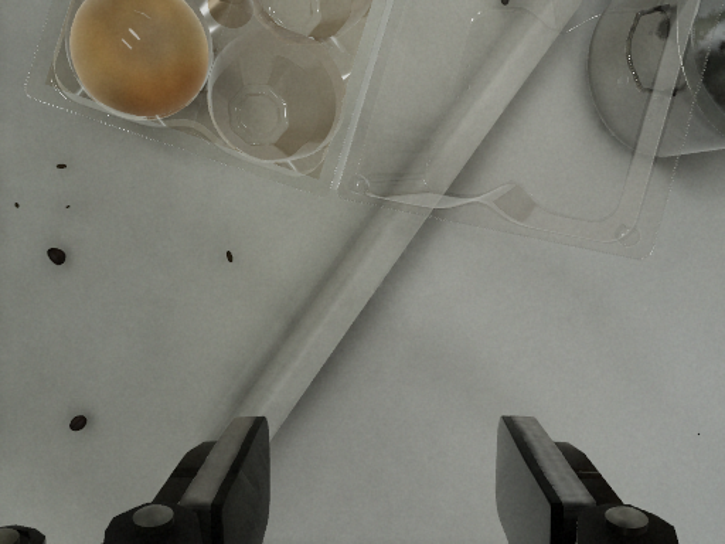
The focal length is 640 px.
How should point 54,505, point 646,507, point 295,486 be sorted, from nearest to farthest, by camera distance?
point 54,505 → point 295,486 → point 646,507

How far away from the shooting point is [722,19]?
26.6 cm

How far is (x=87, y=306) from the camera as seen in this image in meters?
0.255

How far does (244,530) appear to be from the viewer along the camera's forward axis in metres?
0.101

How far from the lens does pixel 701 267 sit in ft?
1.160

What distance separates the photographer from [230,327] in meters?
0.272

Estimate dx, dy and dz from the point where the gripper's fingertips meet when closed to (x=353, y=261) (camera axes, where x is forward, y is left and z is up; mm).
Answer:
(137, 8, 43)

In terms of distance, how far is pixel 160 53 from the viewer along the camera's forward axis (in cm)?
19.4

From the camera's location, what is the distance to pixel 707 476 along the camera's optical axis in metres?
0.364

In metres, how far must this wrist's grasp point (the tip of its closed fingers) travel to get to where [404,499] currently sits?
0.191

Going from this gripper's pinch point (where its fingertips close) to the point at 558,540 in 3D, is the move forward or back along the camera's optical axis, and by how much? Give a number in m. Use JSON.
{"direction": "back", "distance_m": 0.040}

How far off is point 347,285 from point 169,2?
0.121m

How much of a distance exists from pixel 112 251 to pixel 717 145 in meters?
0.270

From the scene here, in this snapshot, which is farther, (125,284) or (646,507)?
(646,507)

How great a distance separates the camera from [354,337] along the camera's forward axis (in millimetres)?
295

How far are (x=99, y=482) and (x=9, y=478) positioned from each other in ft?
0.109

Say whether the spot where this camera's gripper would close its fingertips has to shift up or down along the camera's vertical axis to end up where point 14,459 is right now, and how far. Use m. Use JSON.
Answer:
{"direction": "down", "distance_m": 0.035}

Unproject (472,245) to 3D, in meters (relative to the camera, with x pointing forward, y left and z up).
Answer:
(0.310, -0.053, 0.013)

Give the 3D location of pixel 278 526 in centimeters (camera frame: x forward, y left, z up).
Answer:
(28.9, 3.8, -11.5)

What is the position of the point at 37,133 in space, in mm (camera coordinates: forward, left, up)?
(246, 125, 53)

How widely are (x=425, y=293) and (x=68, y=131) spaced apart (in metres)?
0.168

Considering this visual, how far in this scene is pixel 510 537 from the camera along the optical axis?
0.118 metres

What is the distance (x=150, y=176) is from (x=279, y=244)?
0.059 meters

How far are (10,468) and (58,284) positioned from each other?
7.4 cm

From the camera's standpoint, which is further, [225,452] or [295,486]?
[295,486]

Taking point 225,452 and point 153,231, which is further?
point 153,231

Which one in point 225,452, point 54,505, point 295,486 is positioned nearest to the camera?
point 225,452
